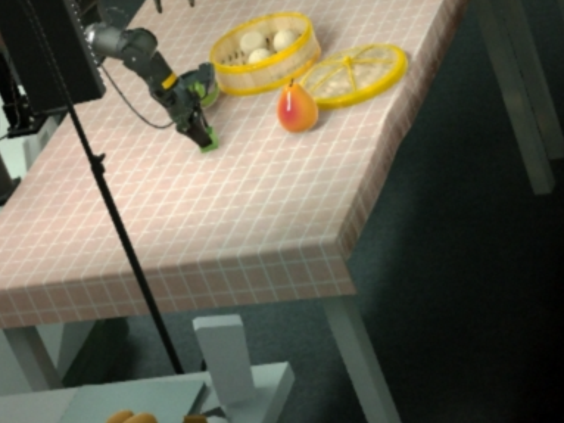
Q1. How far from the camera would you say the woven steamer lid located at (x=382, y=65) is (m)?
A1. I'd say 4.05 metres.

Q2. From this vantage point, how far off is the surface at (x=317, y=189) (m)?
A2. The surface at (x=317, y=189) sits about 3.76 metres away.

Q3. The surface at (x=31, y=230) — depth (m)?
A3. About 4.00 metres.

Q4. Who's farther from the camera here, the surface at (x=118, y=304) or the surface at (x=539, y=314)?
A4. I'd go with the surface at (x=539, y=314).

